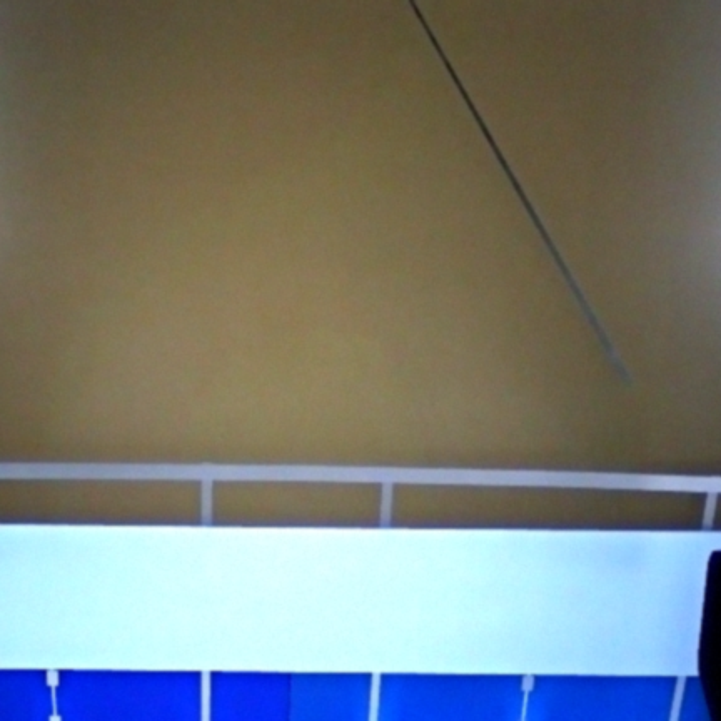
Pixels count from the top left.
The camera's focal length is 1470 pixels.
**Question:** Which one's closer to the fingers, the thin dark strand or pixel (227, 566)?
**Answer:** Looks like pixel (227, 566).

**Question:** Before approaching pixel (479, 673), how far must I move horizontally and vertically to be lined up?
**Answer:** That's 21mm right and 16mm down.

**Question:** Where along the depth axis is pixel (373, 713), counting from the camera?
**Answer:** 176mm.

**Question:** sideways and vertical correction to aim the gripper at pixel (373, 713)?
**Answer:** The offset is 9mm right and 23mm down.

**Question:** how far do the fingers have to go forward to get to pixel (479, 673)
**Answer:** About 14mm.

